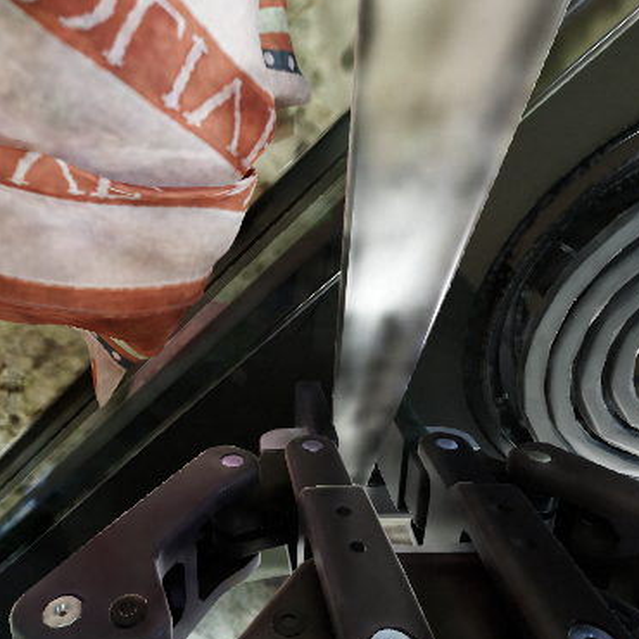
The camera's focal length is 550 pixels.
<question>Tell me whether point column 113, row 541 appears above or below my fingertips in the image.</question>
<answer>below</answer>
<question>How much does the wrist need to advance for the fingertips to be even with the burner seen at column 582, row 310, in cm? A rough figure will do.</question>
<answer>3 cm</answer>
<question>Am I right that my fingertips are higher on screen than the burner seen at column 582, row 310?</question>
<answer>no</answer>
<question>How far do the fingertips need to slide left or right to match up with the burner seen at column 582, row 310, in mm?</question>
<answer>89 mm right</answer>
